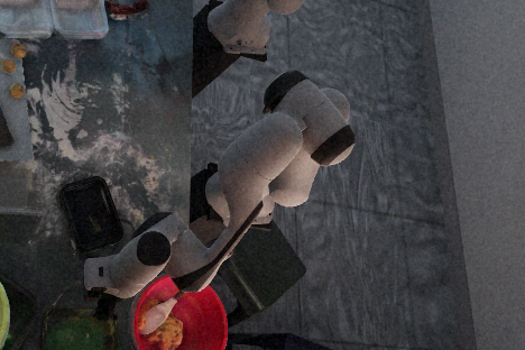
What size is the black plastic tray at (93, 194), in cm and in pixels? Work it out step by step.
Actual size ≈ 18.3 cm
Edges: (80, 180), (103, 247)
Size in the image = √((103 - 80)² + (247 - 180)²) = 71 px
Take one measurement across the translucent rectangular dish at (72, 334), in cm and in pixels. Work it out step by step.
Actual size ≈ 18.2 cm
Edges: (40, 335), (117, 335)
Size in the image = 117 - 40 = 77 px
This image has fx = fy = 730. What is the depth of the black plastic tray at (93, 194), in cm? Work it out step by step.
Distance from the camera = focal length × actual size / size in the image = 730 × 18.3 / 71 = 188.2 cm
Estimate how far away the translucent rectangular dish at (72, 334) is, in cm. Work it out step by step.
Distance from the camera = focal length × actual size / size in the image = 730 × 18.2 / 77 = 172.5 cm
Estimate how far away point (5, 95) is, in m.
1.90
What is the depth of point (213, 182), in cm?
205.9
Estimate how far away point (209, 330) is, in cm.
186.7
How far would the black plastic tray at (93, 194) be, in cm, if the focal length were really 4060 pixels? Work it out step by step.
Distance from the camera = focal length × actual size / size in the image = 4060 × 18.3 / 71 = 1046.5 cm
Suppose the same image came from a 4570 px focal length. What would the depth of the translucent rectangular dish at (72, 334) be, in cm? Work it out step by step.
Distance from the camera = focal length × actual size / size in the image = 4570 × 18.2 / 77 = 1080.2 cm
